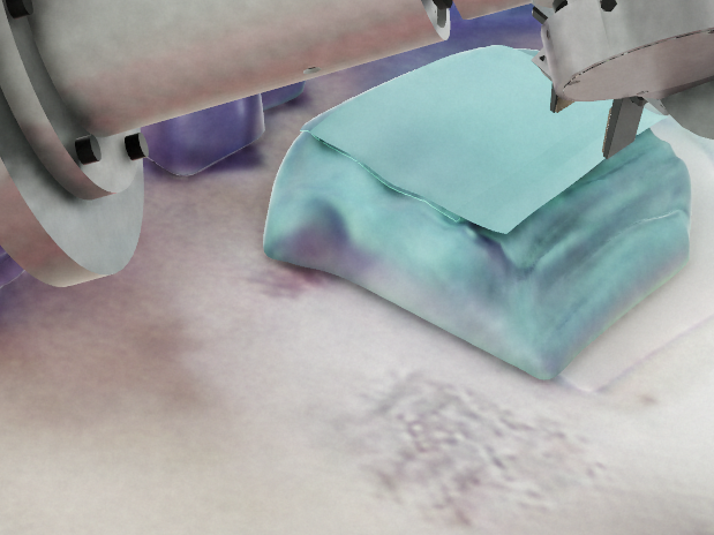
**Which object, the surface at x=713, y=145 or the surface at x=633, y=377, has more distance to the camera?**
My answer is the surface at x=713, y=145.

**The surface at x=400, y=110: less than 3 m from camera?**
Yes.

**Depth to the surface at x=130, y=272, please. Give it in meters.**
1.5 m, roughly.

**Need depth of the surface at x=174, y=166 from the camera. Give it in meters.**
1.6 m, roughly.

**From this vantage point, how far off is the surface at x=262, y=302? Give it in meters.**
1.5 m.

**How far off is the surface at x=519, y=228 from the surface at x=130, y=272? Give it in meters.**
Looks like 0.3 m.

